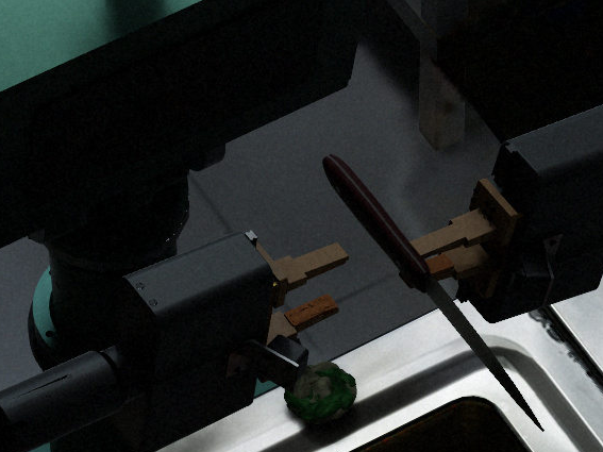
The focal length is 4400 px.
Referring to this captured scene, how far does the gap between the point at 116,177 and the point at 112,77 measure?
166 mm

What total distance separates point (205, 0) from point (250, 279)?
0.340m

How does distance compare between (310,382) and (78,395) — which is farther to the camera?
(310,382)

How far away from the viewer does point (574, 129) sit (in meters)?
2.861

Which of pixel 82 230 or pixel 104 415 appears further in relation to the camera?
pixel 82 230

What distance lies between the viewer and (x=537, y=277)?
284.2 centimetres

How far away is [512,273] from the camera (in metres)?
2.854

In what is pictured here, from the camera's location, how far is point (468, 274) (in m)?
2.872

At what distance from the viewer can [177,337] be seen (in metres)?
2.746

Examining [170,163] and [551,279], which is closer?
[551,279]

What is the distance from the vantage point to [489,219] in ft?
9.364

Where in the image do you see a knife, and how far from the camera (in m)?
[349, 188], 2.864 m

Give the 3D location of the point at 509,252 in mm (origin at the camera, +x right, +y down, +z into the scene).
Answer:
(136, 17, 2869)

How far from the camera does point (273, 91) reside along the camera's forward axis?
3.218 m

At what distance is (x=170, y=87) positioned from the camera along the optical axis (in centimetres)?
311.8

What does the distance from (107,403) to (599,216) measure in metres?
0.363

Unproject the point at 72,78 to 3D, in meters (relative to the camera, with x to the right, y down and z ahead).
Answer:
(-0.157, -0.102, 3.031)

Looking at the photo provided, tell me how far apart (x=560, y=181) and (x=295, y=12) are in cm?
35.7
